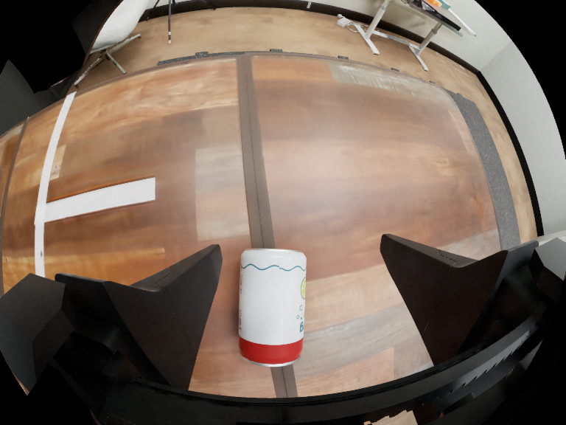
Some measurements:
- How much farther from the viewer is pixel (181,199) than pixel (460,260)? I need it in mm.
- 137 millimeters
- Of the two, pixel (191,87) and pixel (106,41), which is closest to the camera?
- pixel (191,87)
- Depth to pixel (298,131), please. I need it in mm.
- 236 millimeters
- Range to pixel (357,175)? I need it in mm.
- 235 millimeters
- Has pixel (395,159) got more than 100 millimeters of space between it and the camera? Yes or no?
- yes
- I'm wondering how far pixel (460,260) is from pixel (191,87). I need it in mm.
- 307 millimeters
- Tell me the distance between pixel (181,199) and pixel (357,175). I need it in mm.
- 191 millimeters
